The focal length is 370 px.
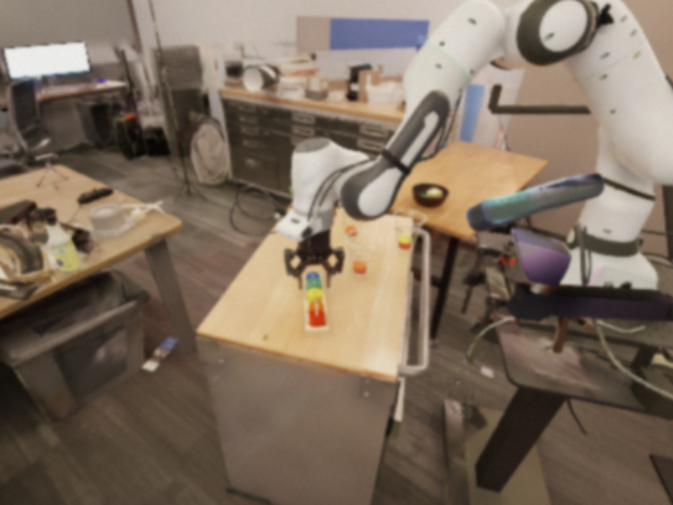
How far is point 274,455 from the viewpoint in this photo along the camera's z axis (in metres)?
1.03

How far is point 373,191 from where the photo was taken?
0.66 metres

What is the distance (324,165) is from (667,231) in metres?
1.02

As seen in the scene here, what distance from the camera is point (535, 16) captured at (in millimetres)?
586

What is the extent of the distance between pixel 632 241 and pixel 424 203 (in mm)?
958

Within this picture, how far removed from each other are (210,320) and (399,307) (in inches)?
18.03

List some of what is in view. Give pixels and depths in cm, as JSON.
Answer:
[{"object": "spray bottle", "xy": [68, 264], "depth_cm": 122.2}]

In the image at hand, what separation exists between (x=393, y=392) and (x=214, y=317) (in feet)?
1.43

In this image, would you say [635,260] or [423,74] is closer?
[423,74]

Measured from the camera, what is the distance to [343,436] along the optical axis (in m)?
0.90

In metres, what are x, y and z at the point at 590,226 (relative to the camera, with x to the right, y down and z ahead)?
(0.546, -0.055, 0.839)

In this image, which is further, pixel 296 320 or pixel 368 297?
pixel 368 297

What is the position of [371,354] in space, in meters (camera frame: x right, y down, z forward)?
(0.072, 0.218, 0.791)

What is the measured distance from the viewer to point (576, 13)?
1.888 ft

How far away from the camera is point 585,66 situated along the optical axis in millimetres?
678

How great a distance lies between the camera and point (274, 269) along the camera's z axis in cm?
103.1

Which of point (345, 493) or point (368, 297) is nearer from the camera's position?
point (368, 297)

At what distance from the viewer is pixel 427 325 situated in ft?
2.97
